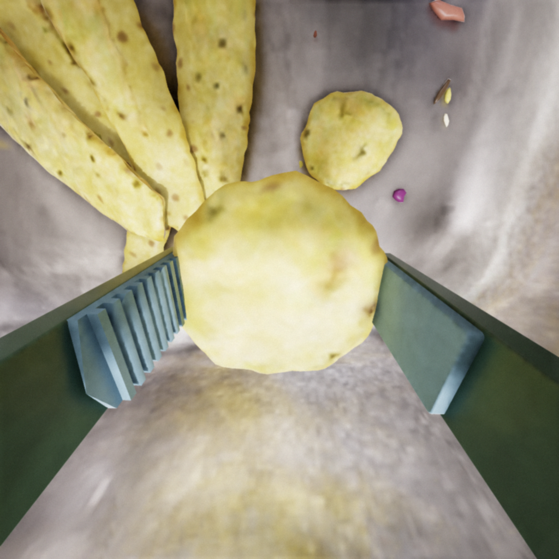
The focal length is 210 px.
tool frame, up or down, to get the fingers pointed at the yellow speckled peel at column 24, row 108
To aim directly at the yellow speckled peel at column 24, row 108, the end effector must shift, in its own frame, up.
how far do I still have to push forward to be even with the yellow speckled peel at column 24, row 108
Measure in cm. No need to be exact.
The along-axis distance from the fingertips to the yellow speckled peel at column 24, row 108 works out to 9 centimeters.
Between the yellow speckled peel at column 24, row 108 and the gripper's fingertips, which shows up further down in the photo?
The gripper's fingertips are further down in the photo.
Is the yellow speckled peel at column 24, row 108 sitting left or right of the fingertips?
To line up with the yellow speckled peel at column 24, row 108, the gripper must shift left.
